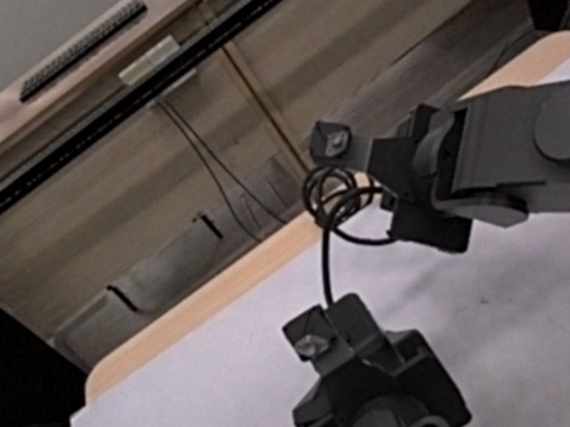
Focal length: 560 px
Q: The point at (133, 389): more than 400 mm from the lens or not?
A: Yes.
Q: distance from the point at (214, 339) to the point at (279, 382)? Reply in plain English.
A: About 132 mm.
Q: I want the one farther from the camera, the point at (279, 382) or the point at (214, 339). Reply in plain English.
A: Looks like the point at (214, 339).
Q: how far is the point at (238, 268) from the point at (474, 186) in real life
Reply in plain English.
A: Around 487 mm, point to point.
Q: Can you tell how far the point at (474, 186) is from the camera? Reply in plain English.
A: Somewhere near 323 mm.
